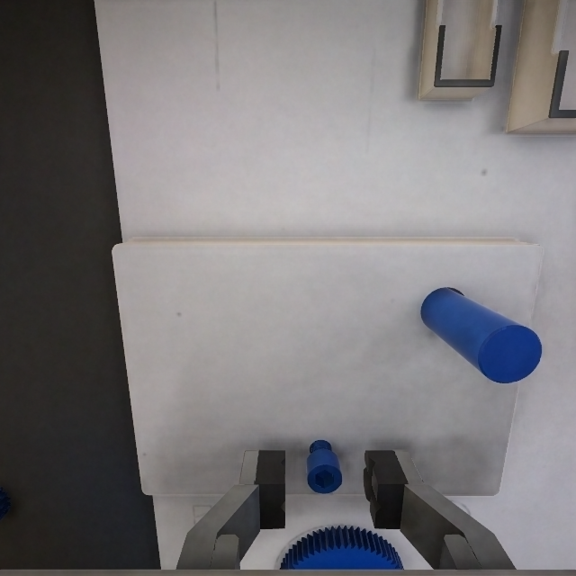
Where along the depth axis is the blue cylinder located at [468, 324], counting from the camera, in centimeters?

About 9.1 centimeters from the camera.

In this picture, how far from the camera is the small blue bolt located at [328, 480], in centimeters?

12.1 centimeters from the camera.

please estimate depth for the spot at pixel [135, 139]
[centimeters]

Its depth is about 11.8 centimeters.

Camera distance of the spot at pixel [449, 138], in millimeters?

Somewhere near 118 millimeters.

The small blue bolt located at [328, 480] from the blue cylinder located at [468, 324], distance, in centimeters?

They're about 7.7 centimeters apart.

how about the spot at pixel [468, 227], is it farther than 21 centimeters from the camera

No.

